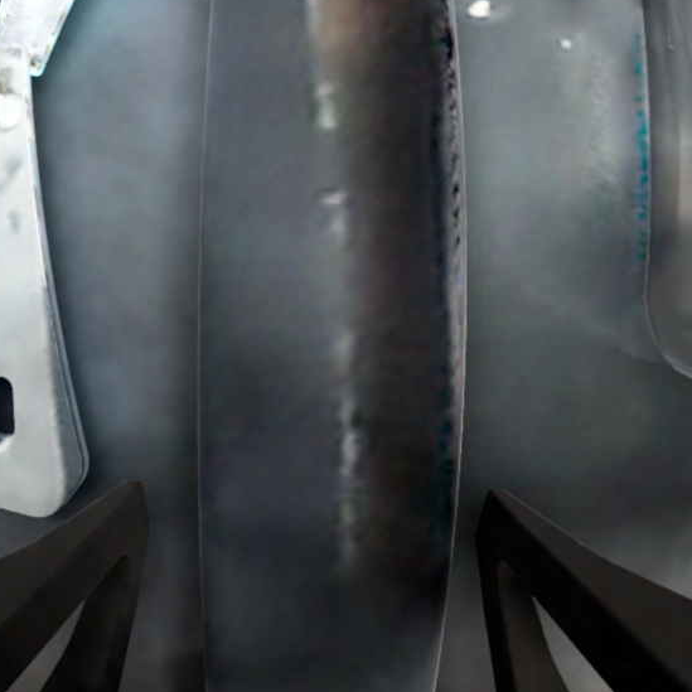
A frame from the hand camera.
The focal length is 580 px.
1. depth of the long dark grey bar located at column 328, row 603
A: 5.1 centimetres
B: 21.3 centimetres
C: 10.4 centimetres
C: 10.4 centimetres
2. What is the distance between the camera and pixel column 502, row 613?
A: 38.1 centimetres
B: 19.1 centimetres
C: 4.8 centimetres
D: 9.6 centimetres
D: 9.6 centimetres
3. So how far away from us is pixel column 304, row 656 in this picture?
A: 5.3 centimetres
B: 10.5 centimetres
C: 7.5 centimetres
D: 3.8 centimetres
B: 10.5 centimetres
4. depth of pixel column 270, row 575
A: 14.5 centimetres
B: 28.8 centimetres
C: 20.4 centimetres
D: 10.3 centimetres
D: 10.3 centimetres
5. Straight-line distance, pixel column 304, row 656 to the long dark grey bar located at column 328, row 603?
1.4 centimetres
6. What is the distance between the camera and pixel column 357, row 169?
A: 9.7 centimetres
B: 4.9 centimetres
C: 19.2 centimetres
A: 9.7 centimetres
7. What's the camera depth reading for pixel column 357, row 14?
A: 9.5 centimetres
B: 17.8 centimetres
A: 9.5 centimetres
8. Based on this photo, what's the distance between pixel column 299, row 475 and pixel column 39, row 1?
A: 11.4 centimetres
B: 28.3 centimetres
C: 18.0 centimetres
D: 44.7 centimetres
A: 11.4 centimetres
